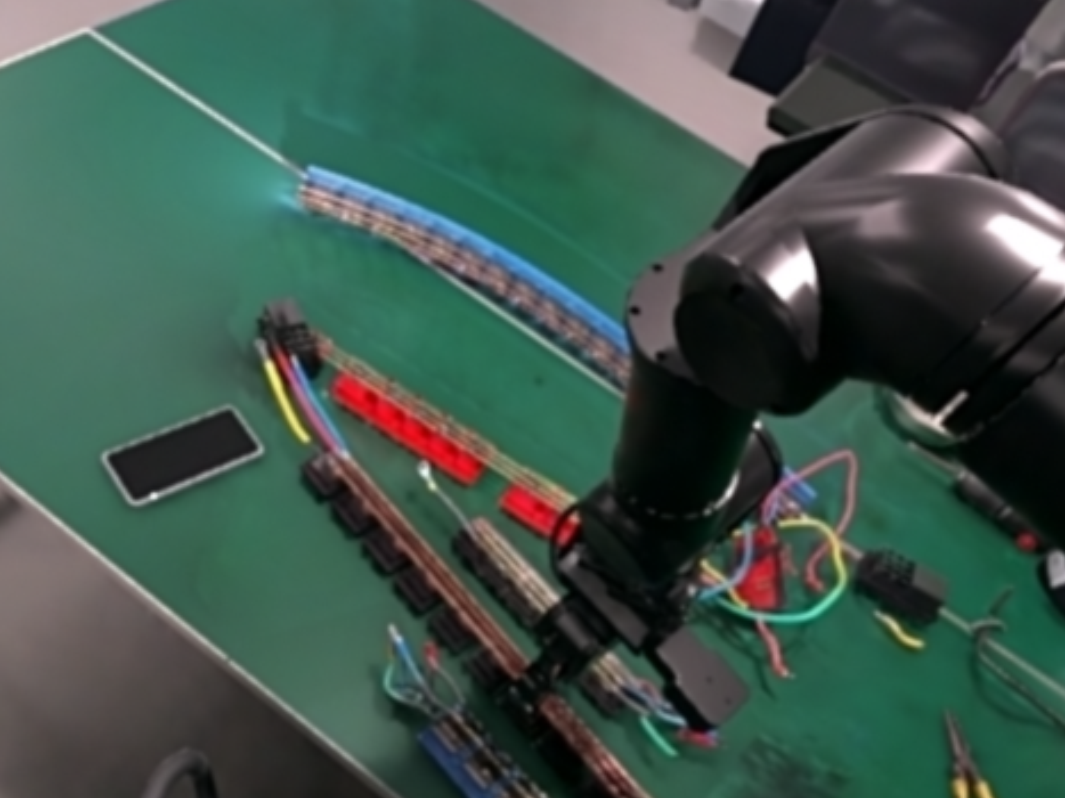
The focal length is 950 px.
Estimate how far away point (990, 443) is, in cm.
30.6
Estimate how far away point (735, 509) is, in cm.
60.3
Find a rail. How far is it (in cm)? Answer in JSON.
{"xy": [466, 621], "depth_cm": 93.7}
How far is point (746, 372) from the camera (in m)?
0.37
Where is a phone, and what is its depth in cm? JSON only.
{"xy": [208, 452], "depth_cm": 100.9}
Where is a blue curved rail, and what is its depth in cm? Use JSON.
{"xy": [509, 272], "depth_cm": 123.0}
